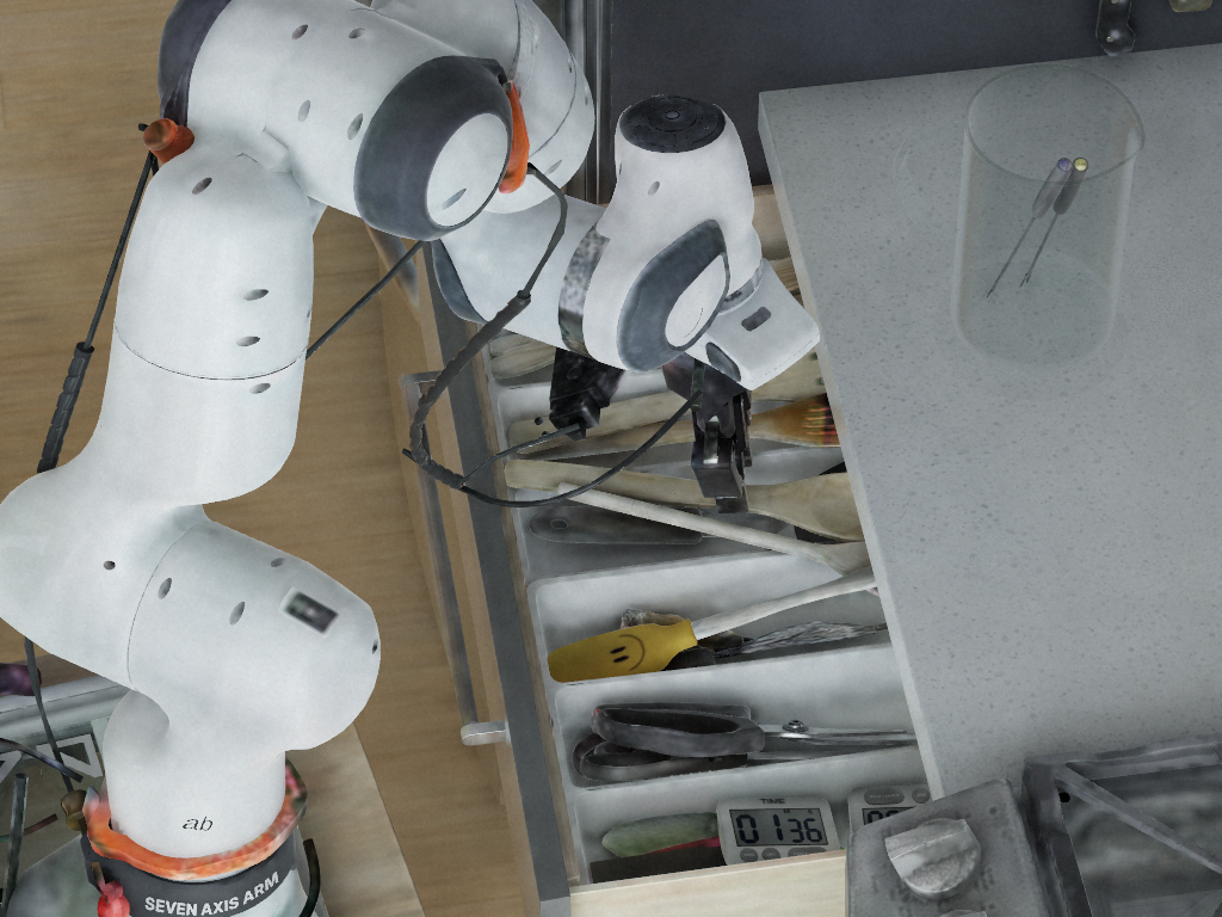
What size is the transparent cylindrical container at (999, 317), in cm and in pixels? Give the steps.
True span ≈ 23.3 cm
Edge pixels: (997, 394), (1026, 65)
Span in pixels = √((1026 - 997)² + (394 - 65)²) = 330 px
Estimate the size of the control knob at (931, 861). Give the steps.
True span ≈ 5.3 cm
Edge pixels: (899, 875), (978, 842)
Span in pixels = √((978 - 899)² + (875 - 842)²) = 86 px
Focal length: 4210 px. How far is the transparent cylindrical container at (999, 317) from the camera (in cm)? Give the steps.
Depth = focal length · true span / span in pixels = 4210 · 23.3 / 330 = 297.3 cm
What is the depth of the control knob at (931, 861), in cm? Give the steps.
Depth = focal length · true span / span in pixels = 4210 · 5.3 / 86 = 259.5 cm
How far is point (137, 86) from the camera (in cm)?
444.7
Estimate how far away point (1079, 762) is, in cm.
265.0
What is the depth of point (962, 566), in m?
2.813
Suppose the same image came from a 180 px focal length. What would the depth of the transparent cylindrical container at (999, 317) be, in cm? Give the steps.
Depth = focal length · true span / span in pixels = 180 · 23.3 / 330 = 12.7 cm
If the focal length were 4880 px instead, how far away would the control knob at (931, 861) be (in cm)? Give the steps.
Depth = focal length · true span / span in pixels = 4880 · 5.3 / 86 = 300.7 cm
